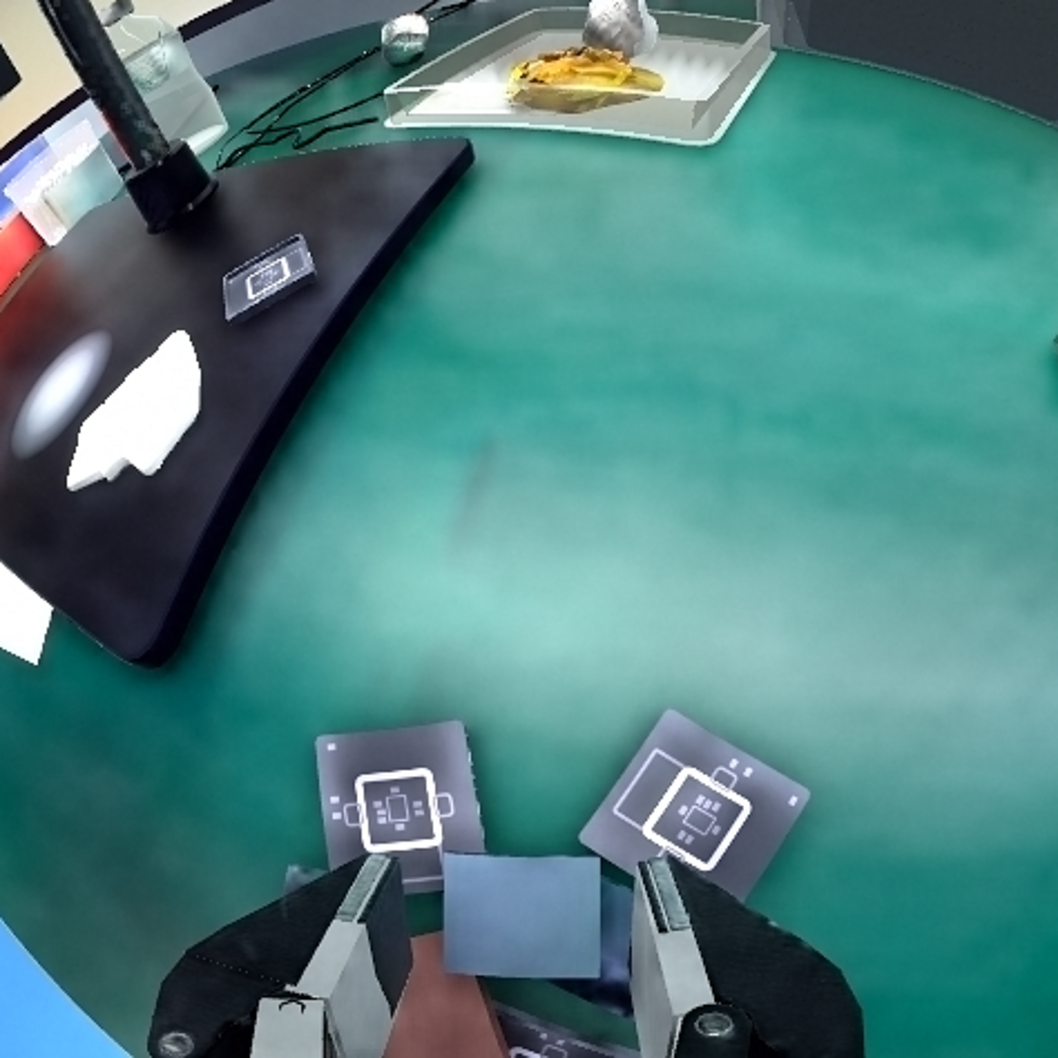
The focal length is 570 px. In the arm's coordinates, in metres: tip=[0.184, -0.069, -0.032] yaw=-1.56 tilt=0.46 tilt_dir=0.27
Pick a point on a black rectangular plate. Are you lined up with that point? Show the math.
Black rectangular plate: at (146, 597)
Spot straight below the gripper: (531, 905)
Gap right in the image ≈ -0.118 m
Gap up in the image ≈ 0.069 m
Image right, in the arm's axes = (cos(yaw), sin(yaw)) = (cos(-1.56), sin(-1.56)) = (0.011, -1.000)
Image up, in the arm's axes = (-sin(yaw), cos(yaw)) = (1.000, 0.011)
Move = gap right · image right + gap up · image up = -0.118 · (0.011, -1.000) + 0.069 · (1.000, 0.011) = (0.068, 0.119) m
Goal = tip + move = (0.184, -0.069) + (0.068, 0.119) = (0.252, 0.050) m
Distance to move = √(0.068² + 0.119²) = 0.137 m
Lined up (within 0.02 m)? 0.137 ≥ 0.02, so no
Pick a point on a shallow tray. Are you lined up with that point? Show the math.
Shallow tray: at (739, 54)
Spot straight below the gripper: (531, 905)
Gap right in the image ≈ 0.117 m
Gap up in the image ≈ 0.380 m
Image right, in the arm's axes = (cos(yaw), sin(yaw)) = (cos(-1.56), sin(-1.56)) = (0.011, -1.000)
Image up, in the arm's axes = (-sin(yaw), cos(yaw)) = (1.000, 0.011)
Move = gap right · image right + gap up · image up = 0.117 · (0.011, -1.000) + 0.380 · (1.000, 0.011) = (0.381, -0.113) m
Goal = tip + move = (0.184, -0.069) + (0.381, -0.113) = (0.565, -0.182) m
Distance to move = √(0.381² + (-0.113)²) = 0.397 m
Lined up (within 0.02 m)? 0.397 ≥ 0.02, so no
